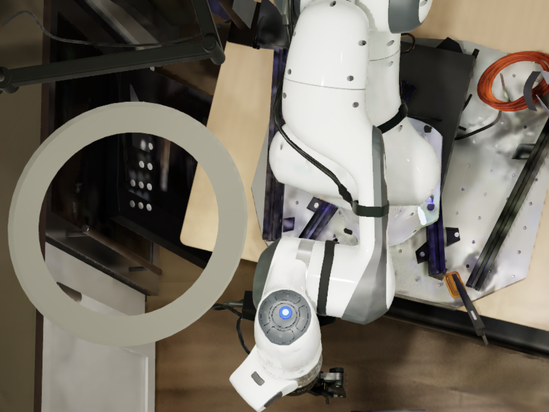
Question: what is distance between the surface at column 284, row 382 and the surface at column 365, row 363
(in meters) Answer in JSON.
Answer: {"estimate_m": 1.39}

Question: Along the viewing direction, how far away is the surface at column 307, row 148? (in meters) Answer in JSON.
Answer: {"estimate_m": 2.51}

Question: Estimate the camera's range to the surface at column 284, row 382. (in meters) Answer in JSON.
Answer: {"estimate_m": 2.32}

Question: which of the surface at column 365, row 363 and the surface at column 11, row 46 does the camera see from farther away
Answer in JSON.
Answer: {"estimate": "surface at column 365, row 363"}

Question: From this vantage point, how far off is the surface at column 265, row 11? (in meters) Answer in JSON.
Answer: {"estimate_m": 2.99}

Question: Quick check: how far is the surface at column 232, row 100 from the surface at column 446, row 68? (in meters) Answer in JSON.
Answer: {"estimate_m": 0.39}

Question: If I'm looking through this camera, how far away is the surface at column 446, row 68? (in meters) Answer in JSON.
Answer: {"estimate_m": 2.90}

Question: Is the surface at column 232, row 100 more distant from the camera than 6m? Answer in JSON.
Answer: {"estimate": false}

